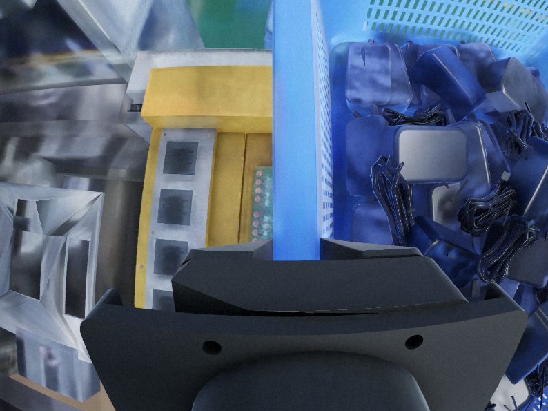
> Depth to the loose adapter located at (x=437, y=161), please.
7.6 inches from the camera.
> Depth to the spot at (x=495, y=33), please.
8.9 inches from the camera.
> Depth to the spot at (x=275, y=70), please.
5.8 inches from the camera.
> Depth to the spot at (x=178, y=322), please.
2.4 inches from the camera.
